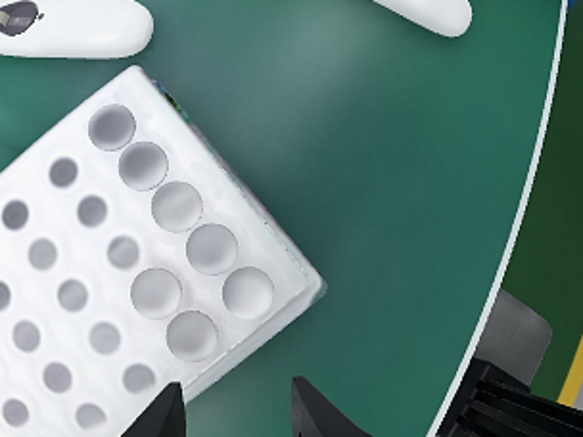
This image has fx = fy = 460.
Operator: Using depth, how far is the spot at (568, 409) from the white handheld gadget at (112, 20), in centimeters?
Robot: Roughly 63.8 centimetres
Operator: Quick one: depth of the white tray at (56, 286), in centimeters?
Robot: Roughly 16.0 centimetres
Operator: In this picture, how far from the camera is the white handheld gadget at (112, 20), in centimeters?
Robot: Roughly 19.0 centimetres
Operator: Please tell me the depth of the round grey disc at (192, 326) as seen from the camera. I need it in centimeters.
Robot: Roughly 16.3 centimetres
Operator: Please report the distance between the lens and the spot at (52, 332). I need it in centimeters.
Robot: Roughly 15.7 centimetres
